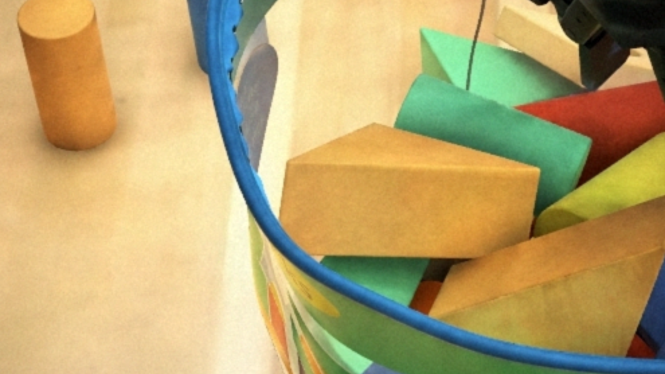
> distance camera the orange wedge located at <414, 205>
Around 0.804 metres.
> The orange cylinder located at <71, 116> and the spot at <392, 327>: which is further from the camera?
The orange cylinder located at <71, 116>.
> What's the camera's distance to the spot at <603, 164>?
Around 0.871 metres.
